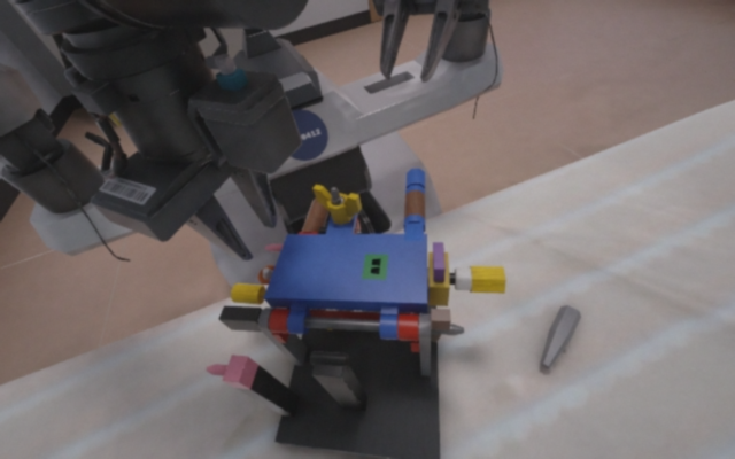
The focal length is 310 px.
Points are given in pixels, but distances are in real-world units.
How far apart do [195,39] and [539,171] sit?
113.4 centimetres

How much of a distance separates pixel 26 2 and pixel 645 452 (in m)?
0.435

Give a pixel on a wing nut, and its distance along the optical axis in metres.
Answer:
(341, 211), 0.270 metres

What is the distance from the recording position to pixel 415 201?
286mm

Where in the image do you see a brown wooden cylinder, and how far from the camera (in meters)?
[418, 215], 0.274 meters

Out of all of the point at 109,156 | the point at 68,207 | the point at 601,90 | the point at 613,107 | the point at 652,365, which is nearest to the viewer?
the point at 109,156

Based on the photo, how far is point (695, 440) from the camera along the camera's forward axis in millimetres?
237

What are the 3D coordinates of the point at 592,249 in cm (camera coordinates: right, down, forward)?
(25.6, 2.3, 35.4)

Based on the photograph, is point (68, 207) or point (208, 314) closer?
point (208, 314)

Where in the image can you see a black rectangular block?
[238,321]

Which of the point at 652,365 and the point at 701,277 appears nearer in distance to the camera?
the point at 652,365

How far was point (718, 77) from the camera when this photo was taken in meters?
1.255

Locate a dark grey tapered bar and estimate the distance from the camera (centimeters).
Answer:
(565,317), 29.5 centimeters

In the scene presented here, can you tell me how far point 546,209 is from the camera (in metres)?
0.403

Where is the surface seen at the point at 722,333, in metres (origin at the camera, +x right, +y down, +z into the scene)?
(0.319, 0.093, 0.279)

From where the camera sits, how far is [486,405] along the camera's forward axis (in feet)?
0.899

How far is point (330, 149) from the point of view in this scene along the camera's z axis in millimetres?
503

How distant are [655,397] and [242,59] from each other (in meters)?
0.683

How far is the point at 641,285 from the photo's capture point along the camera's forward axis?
31.9 cm

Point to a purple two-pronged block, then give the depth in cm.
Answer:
(438, 254), 22.6 cm

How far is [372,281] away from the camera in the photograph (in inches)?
9.35

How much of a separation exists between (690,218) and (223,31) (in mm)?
2000
